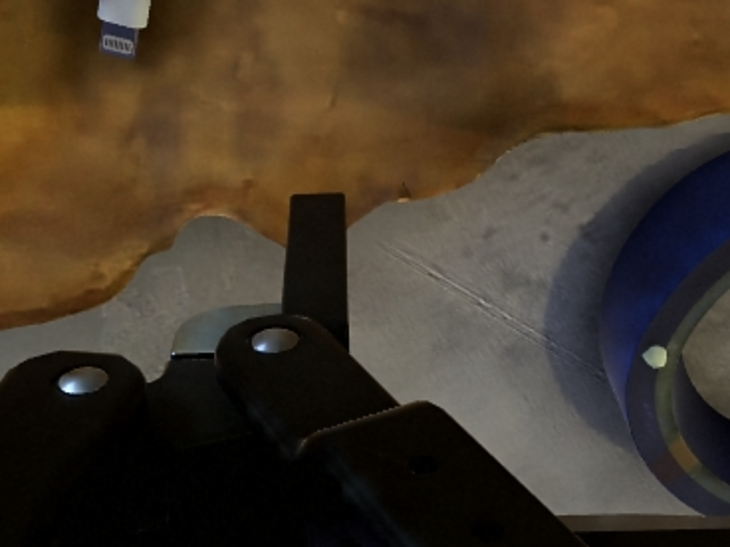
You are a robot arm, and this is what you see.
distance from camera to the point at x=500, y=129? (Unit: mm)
about 213 mm

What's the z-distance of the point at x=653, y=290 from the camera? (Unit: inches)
about 10.3 in

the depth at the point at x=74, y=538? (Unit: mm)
about 116 mm

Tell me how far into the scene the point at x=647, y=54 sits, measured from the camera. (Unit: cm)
about 20.7 cm

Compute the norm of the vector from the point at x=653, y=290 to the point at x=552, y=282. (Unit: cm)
about 2.9 cm

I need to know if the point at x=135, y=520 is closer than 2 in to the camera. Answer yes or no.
no

